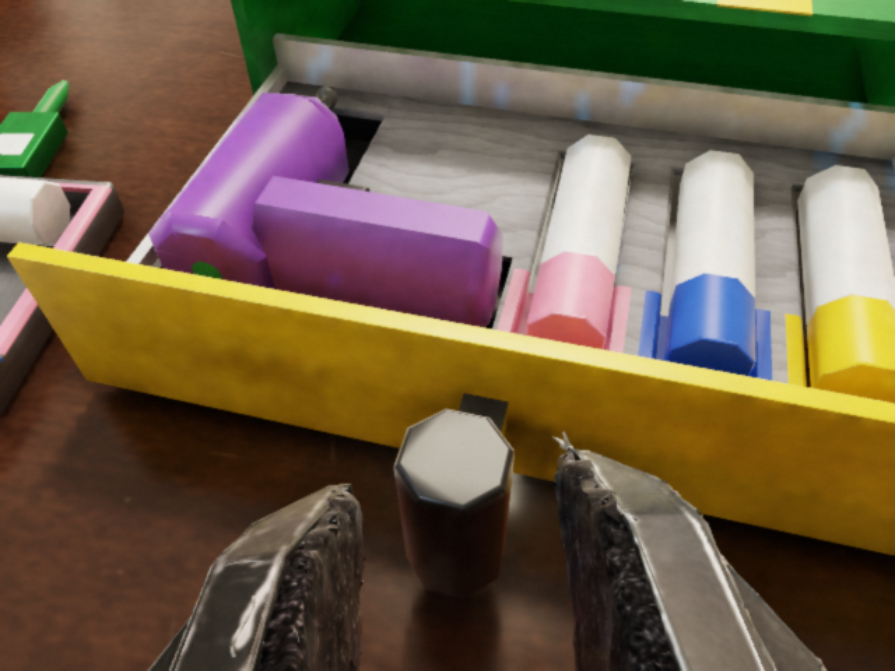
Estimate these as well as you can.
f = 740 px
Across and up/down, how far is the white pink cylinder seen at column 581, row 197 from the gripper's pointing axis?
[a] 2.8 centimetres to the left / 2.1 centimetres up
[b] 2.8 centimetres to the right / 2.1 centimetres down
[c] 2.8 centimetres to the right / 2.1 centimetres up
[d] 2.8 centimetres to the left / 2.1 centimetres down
c

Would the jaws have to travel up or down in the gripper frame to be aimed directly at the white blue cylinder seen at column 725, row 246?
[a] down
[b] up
b

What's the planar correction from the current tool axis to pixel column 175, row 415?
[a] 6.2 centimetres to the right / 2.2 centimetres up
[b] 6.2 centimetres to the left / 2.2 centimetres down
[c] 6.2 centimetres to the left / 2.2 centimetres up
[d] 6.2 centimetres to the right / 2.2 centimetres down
b

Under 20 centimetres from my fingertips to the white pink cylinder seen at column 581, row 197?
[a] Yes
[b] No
a

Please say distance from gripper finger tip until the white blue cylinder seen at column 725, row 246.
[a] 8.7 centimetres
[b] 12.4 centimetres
a

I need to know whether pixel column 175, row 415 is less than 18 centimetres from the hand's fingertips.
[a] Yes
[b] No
a

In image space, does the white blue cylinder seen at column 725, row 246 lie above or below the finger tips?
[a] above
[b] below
a

